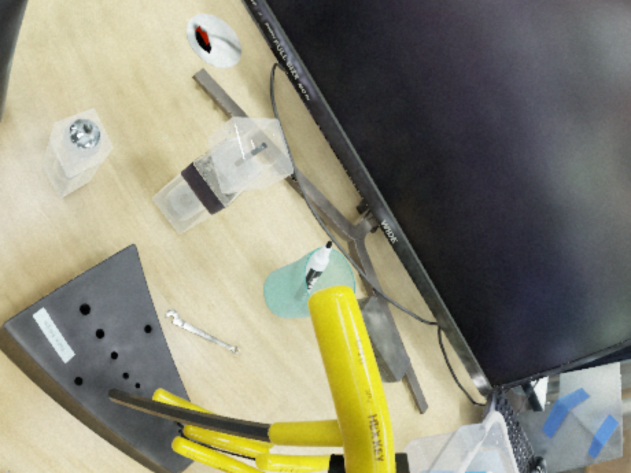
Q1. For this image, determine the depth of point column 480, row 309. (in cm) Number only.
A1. 52.9

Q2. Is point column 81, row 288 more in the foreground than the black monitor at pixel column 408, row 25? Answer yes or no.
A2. Yes.

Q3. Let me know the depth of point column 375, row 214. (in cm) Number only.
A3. 51.3

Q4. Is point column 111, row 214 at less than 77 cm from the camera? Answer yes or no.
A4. Yes.

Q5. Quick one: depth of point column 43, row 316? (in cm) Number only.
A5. 23.6

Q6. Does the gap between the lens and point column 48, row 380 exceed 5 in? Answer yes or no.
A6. Yes.

